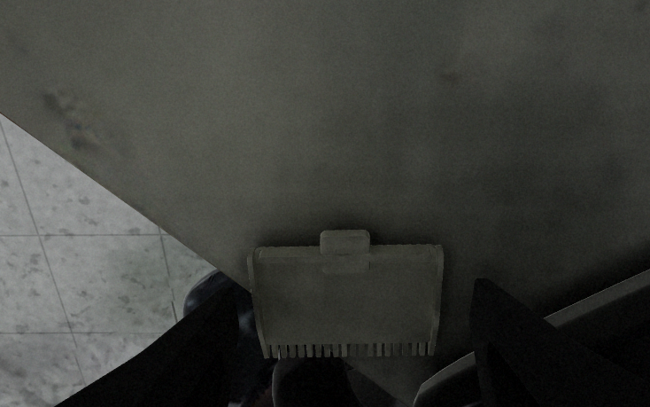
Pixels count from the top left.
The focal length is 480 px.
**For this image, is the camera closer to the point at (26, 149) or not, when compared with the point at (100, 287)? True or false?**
true

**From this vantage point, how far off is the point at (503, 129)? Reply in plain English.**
Close to 10.7 cm.

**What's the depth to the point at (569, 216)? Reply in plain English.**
Roughly 11.6 cm from the viewpoint.

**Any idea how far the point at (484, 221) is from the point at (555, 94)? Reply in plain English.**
3.5 cm or so.

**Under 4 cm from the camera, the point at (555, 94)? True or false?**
false

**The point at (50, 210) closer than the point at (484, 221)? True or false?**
false

